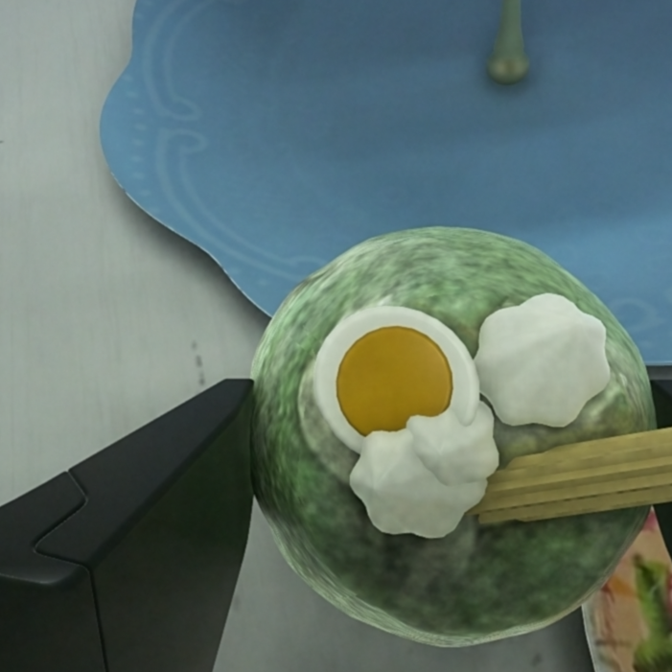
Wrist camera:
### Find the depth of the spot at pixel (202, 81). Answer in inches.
11.0

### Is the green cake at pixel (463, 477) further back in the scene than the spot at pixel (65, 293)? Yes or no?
No.

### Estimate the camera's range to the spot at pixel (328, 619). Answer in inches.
7.0

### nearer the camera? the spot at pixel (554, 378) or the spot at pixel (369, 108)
spot at pixel (554, 378)

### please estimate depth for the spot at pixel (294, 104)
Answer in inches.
10.9

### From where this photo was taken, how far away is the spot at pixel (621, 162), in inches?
9.7

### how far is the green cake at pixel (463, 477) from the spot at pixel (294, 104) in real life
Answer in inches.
8.7

